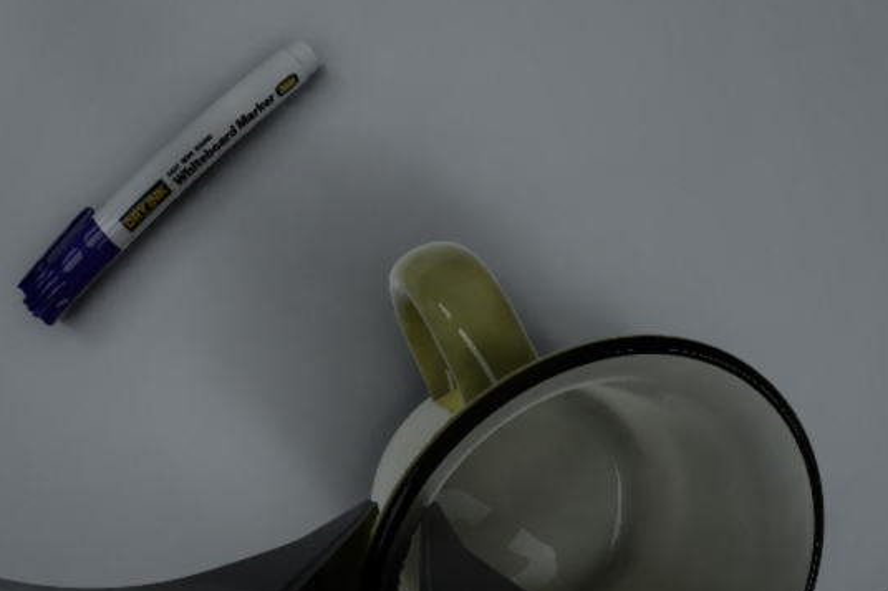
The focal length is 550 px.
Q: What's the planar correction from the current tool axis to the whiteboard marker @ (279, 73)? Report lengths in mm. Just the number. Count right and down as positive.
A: (-46, -75)
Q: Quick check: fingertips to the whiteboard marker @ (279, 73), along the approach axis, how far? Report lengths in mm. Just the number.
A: 107
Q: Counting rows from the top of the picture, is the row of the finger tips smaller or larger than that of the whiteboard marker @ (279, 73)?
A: larger
